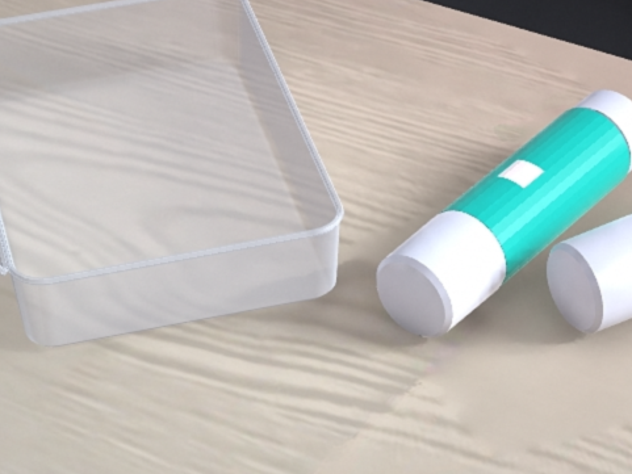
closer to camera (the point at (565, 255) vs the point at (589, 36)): the point at (565, 255)
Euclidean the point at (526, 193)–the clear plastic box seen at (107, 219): 5 in
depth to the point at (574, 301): 24 in
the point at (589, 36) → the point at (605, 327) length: 32 in
